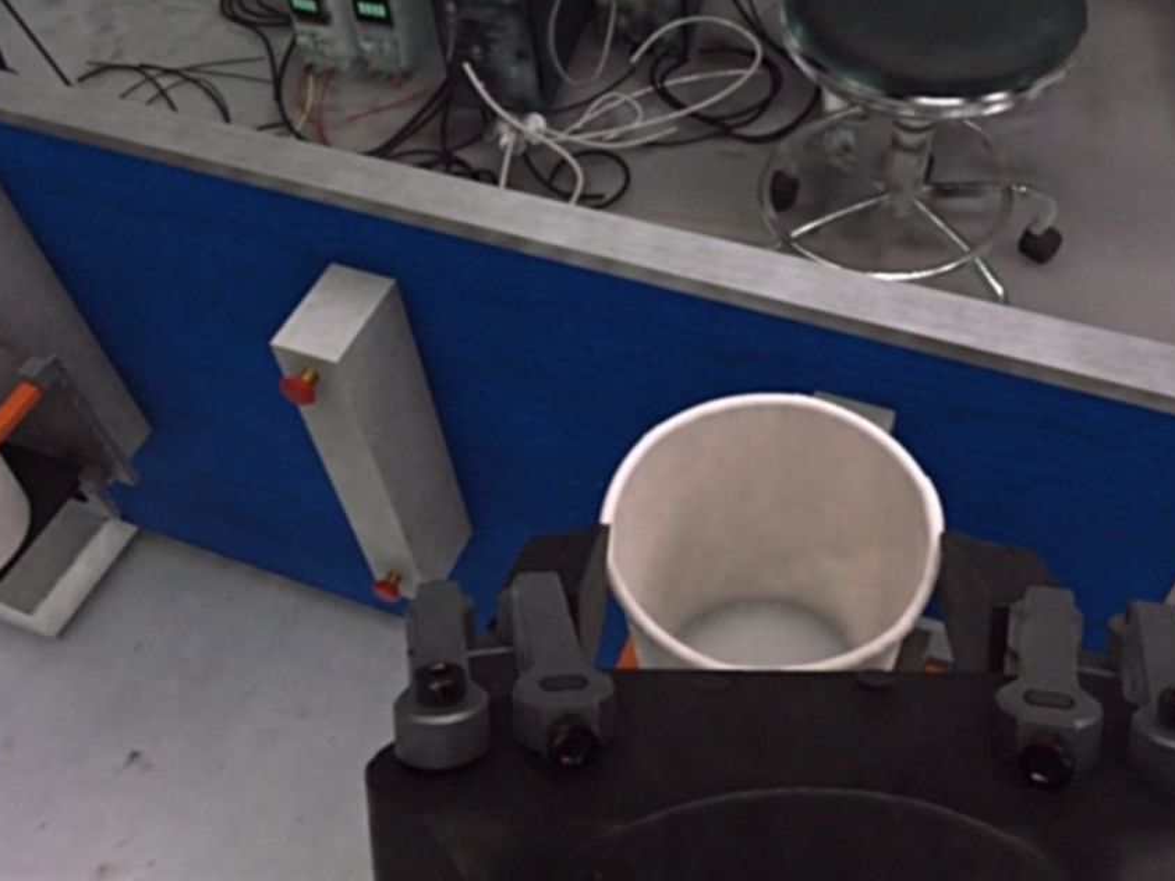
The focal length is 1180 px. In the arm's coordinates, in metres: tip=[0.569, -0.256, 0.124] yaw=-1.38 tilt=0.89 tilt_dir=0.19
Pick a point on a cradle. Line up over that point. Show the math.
Cradle: at (50, 453)
Spot straight below the gripper: (760, 671)
Offset right in the image ≈ -0.266 m
Offset up in the image ≈ 0.126 m
Image right, in the arm's axes = (cos(yaw), sin(yaw)) = (cos(-1.38), sin(-1.38)) = (0.190, -0.982)
Image up, in the arm's axes = (-sin(yaw), cos(yaw)) = (0.982, 0.190)
Move = offset right * image right + offset up * image up = -0.266 * (0.190, -0.982) + 0.126 * (0.982, 0.190) = (0.073, 0.285) m
Target = tip + move = (0.569, -0.256) + (0.073, 0.285) = (0.642, 0.029) m
Distance to move = sqrt(0.073^2 + 0.285^2) = 0.294 m
Lined up already (within 0.02 m)? 0.294 >= 0.02, so no
